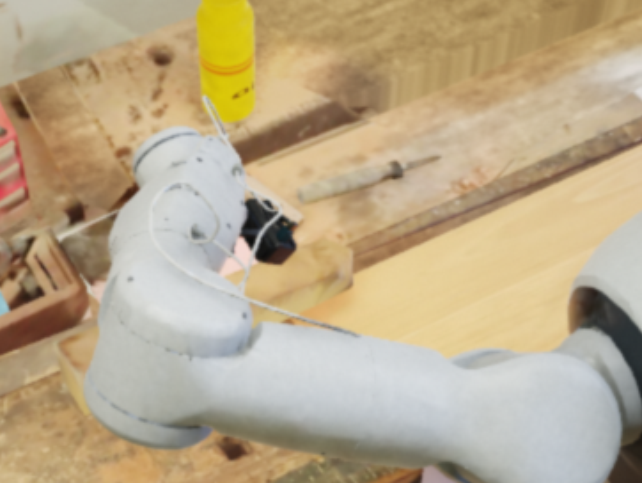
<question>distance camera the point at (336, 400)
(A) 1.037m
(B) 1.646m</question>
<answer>(A) 1.037m</answer>
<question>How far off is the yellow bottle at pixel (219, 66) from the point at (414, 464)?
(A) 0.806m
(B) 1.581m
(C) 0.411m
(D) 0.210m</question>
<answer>(A) 0.806m</answer>
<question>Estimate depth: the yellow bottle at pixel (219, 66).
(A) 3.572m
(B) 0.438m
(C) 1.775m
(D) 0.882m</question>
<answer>(C) 1.775m</answer>
